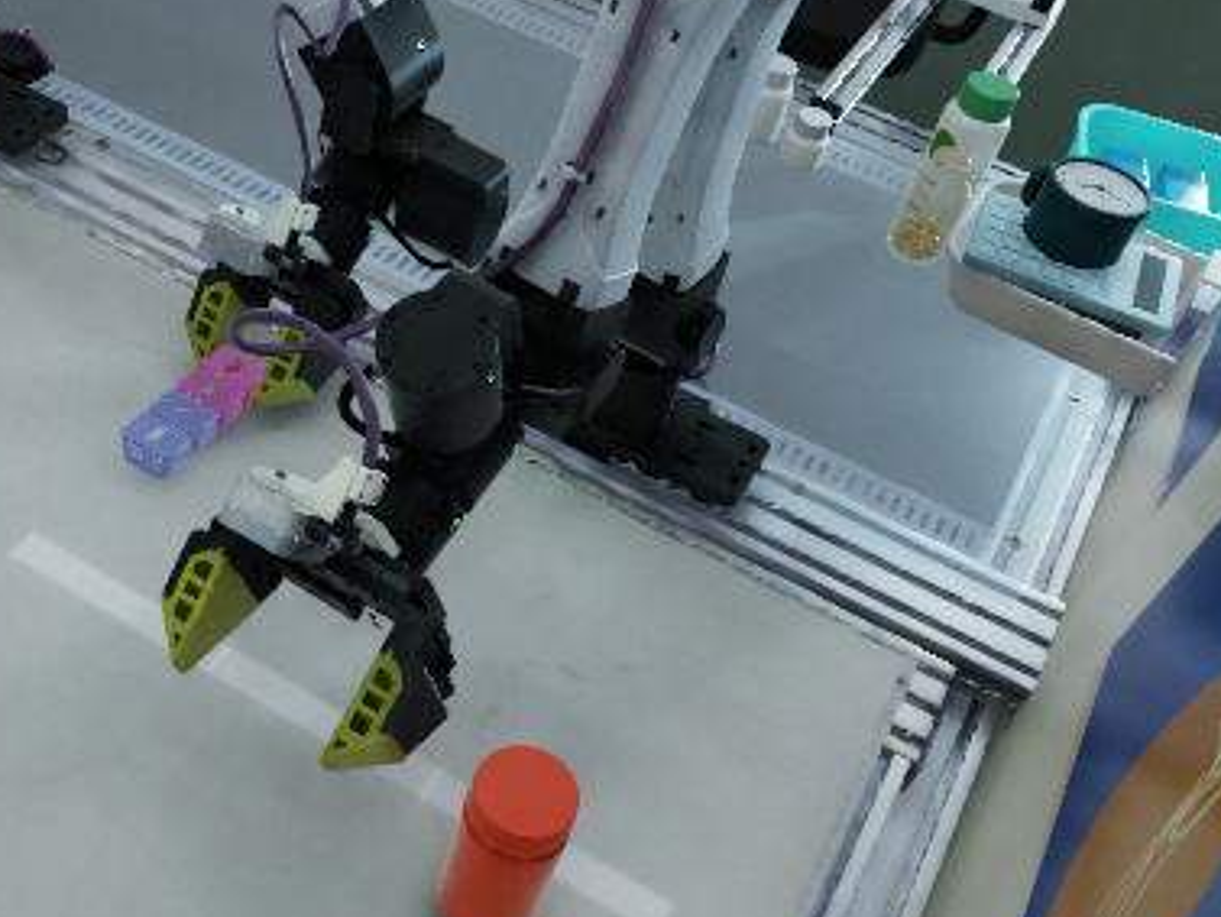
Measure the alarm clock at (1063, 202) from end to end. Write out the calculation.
Real size ≈ 9.1 cm
Edges: (1023, 182), (1131, 236)
Size in the image = sqrt((1131 - 1023)^2 + (236 - 182)^2) = 121 px
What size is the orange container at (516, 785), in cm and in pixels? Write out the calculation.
Real size ≈ 5.1 cm
Edges: (473, 776), (572, 825)
Size in the image = sqrt((572 - 473)^2 + (825 - 776)^2) = 110 px
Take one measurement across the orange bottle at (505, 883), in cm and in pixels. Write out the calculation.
Real size ≈ 4.9 cm
Edges: (447, 862), (541, 897)
Size in the image = sqrt((541 - 447)^2 + (897 - 862)^2) = 100 px
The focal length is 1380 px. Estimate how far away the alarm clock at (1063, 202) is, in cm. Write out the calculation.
Depth = focal length * real size / size in the image = 1380 * 9.1 / 121 = 103.8 cm
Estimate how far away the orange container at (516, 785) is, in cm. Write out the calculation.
Depth = focal length * real size / size in the image = 1380 * 5.1 / 110 = 64.0 cm
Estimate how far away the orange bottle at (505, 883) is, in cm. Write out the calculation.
Depth = focal length * real size / size in the image = 1380 * 4.9 / 100 = 67.6 cm
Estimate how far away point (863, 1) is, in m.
2.151
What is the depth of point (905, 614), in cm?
91.1
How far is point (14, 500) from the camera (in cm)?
86.1
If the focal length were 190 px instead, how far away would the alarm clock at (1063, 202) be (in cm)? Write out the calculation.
Depth = focal length * real size / size in the image = 190 * 9.1 / 121 = 14.3 cm
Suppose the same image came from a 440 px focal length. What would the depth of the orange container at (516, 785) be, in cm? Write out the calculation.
Depth = focal length * real size / size in the image = 440 * 5.1 / 110 = 20.4 cm
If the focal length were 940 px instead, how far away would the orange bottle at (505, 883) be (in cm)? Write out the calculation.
Depth = focal length * real size / size in the image = 940 * 4.9 / 100 = 46.1 cm
